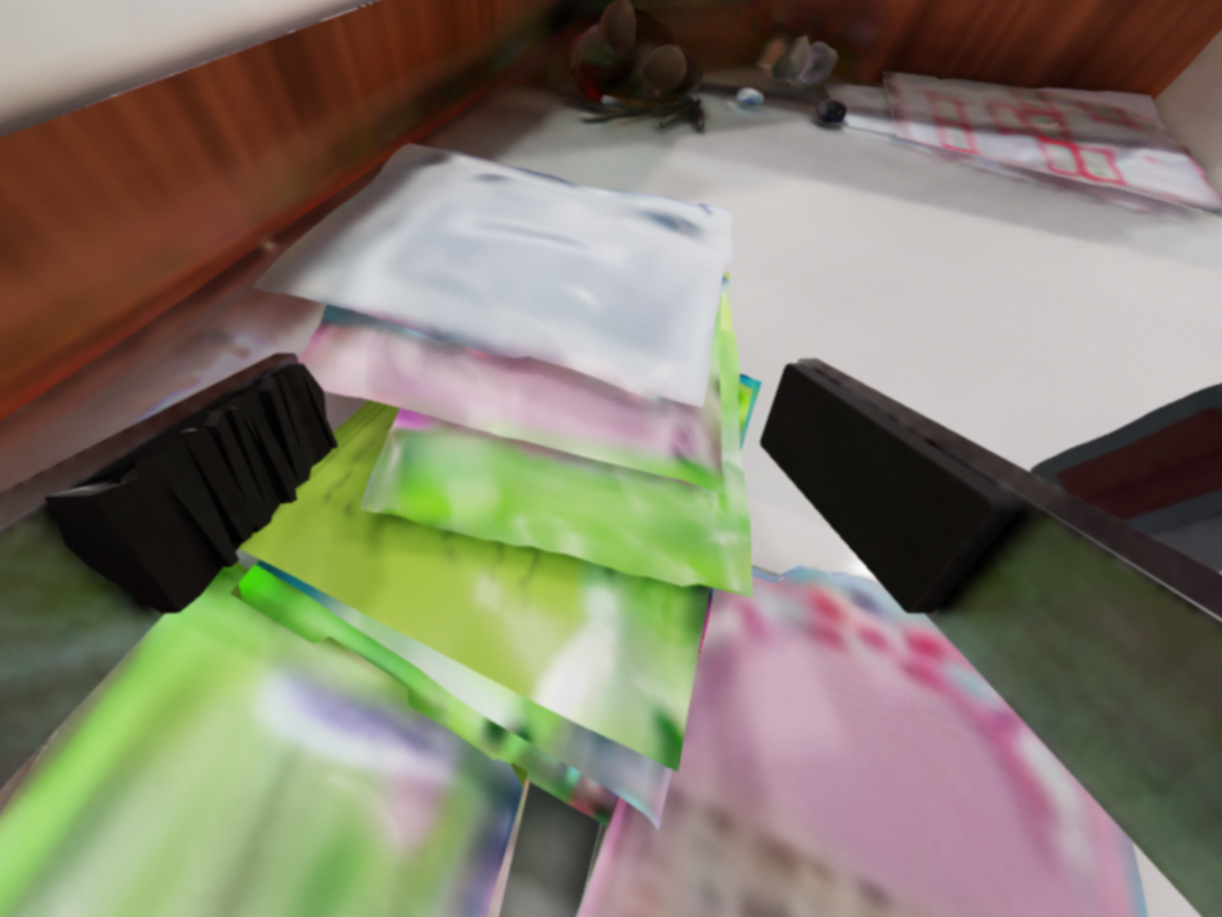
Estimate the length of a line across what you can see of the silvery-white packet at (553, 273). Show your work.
Actual size: about 11.1 cm
Opposite edges: (317, 223), (717, 308)
Size in the image = sqrt((717 - 317)^2 + (308 - 223)^2) = 409 px
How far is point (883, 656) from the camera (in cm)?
10.9
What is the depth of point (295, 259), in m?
0.106
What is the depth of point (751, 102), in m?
0.356
